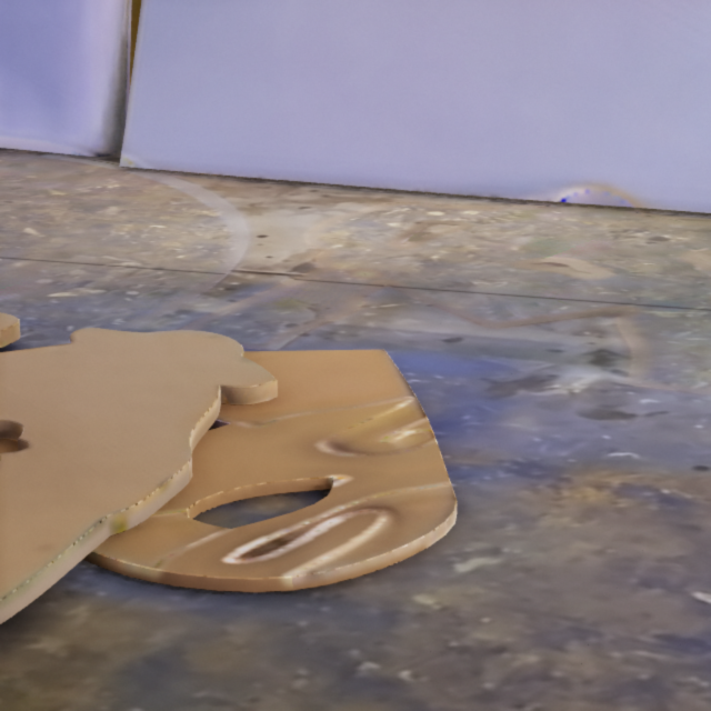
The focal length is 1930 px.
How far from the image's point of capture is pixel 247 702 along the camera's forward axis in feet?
1.21

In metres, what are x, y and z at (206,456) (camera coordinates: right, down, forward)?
(-0.038, 0.025, 0.486)

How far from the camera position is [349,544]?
1.413 feet

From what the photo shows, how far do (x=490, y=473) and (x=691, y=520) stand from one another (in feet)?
0.18

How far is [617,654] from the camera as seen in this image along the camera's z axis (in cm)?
38.7

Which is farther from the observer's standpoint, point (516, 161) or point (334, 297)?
point (516, 161)

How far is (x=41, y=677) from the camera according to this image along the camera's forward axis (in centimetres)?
37.9

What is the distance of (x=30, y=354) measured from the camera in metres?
0.55

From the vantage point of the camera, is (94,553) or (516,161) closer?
(94,553)

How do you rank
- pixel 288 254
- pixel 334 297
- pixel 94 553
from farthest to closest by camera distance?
pixel 288 254, pixel 334 297, pixel 94 553

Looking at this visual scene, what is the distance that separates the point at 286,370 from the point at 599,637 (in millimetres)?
181

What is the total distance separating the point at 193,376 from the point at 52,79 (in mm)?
370

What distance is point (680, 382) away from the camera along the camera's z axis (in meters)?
0.55

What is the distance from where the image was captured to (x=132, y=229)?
73.7 cm

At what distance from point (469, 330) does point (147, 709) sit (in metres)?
0.26

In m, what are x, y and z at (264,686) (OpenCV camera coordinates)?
(-0.018, 0.064, 0.375)

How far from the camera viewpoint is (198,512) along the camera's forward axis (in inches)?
18.00
